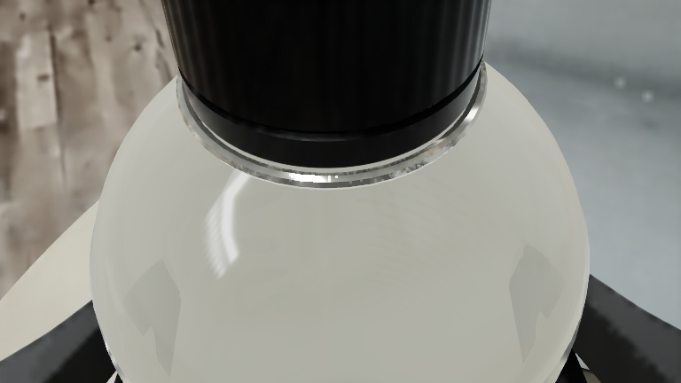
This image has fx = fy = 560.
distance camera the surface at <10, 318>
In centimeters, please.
34.2 cm.
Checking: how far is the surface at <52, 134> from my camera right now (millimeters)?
1417 mm.
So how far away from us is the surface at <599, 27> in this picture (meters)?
0.366 m.
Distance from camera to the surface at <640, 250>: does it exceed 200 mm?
Yes.
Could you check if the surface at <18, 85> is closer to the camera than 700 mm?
No.
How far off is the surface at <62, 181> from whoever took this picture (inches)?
52.3 in.
